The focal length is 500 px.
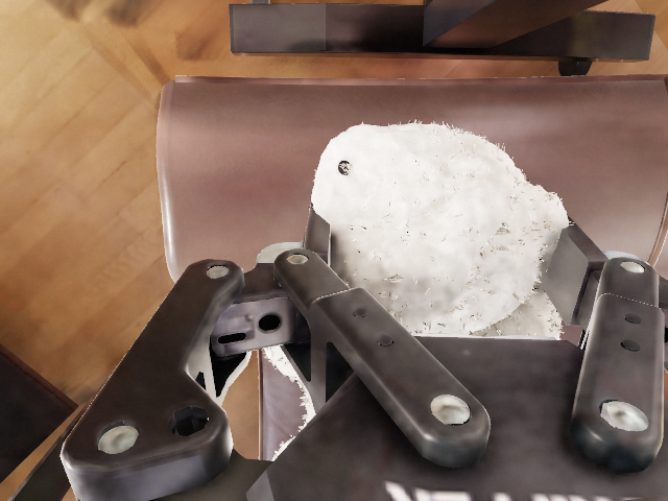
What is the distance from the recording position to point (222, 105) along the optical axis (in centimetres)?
22.8

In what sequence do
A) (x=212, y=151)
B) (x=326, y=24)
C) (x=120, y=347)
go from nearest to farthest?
1. (x=212, y=151)
2. (x=326, y=24)
3. (x=120, y=347)

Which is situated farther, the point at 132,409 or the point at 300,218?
the point at 300,218

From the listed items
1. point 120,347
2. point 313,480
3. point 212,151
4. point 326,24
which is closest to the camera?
point 313,480

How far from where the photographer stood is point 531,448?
0.250 feet

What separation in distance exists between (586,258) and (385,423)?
0.079m

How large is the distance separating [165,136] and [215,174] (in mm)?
28

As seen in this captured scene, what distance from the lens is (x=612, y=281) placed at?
113 millimetres

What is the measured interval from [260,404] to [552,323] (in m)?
0.364

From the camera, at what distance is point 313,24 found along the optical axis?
0.700m

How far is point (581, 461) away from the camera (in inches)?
2.92

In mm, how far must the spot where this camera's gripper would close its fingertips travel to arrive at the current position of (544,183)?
96

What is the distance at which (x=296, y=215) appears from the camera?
232 mm

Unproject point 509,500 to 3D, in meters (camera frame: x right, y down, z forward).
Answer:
(0.024, 0.035, 0.069)

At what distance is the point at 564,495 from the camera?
69 mm

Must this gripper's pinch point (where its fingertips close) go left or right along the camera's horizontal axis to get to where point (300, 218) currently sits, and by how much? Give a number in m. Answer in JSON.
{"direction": "left", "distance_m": 0.049}

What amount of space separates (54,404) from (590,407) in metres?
0.827

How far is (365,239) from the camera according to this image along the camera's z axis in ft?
0.406

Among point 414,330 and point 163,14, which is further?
point 163,14

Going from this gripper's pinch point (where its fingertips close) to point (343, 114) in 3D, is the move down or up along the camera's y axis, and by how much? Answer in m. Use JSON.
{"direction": "up", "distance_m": 0.052}

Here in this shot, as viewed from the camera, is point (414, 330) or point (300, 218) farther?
point (300, 218)

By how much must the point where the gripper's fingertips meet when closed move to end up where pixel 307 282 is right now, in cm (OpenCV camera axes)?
(-3.9, 1.8, -5.9)

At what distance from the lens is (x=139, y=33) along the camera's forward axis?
80.8cm

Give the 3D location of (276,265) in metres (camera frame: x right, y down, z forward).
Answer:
(-0.014, 0.004, 0.119)

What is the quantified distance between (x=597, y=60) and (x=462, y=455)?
33.57 inches

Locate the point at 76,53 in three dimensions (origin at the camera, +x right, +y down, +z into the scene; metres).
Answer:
(-0.418, -0.320, 0.811)

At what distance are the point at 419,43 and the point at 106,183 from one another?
1.855 ft
